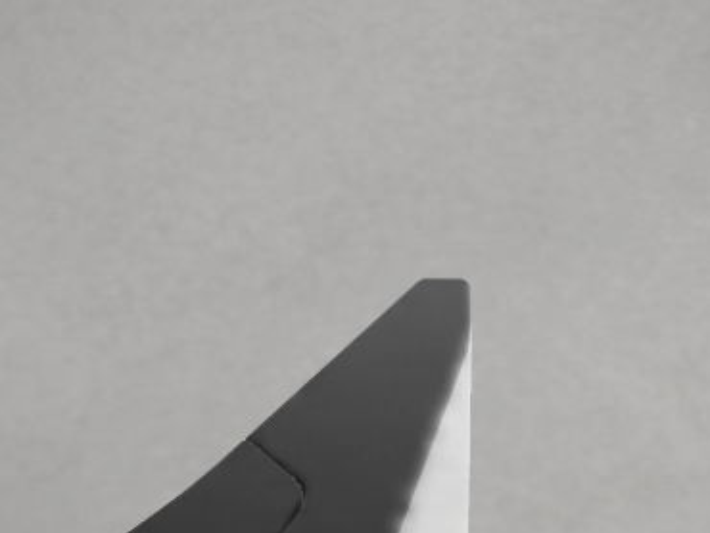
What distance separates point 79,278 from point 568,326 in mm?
150

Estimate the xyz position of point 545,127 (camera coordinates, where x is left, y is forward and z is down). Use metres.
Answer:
(-0.061, 0.441, -0.045)

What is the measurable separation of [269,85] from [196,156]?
3.4cm

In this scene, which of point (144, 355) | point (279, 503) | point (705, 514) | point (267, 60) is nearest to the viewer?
point (279, 503)

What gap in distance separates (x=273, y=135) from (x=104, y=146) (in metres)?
0.054

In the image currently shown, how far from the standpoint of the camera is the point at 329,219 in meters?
0.433

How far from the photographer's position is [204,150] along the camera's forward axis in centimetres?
44.6

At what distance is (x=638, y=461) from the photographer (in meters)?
0.396

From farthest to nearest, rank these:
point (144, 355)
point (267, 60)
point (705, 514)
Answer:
point (267, 60) > point (144, 355) > point (705, 514)

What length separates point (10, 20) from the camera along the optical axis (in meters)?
0.470

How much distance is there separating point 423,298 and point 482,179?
1.096 feet

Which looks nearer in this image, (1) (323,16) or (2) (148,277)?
(2) (148,277)

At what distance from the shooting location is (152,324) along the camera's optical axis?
42.3cm

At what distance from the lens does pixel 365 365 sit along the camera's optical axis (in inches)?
3.58

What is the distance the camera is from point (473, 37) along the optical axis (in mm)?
456

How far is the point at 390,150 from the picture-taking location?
0.441 meters

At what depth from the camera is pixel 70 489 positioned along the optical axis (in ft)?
1.326

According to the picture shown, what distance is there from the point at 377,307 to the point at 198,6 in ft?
0.412

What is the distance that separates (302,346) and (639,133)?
12.8cm

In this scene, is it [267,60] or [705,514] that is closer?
[705,514]

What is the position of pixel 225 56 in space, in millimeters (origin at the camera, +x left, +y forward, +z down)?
(43, 459, -69)

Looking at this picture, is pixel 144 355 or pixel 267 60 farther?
pixel 267 60

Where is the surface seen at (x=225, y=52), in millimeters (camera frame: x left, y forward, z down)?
(43, 460, -71)
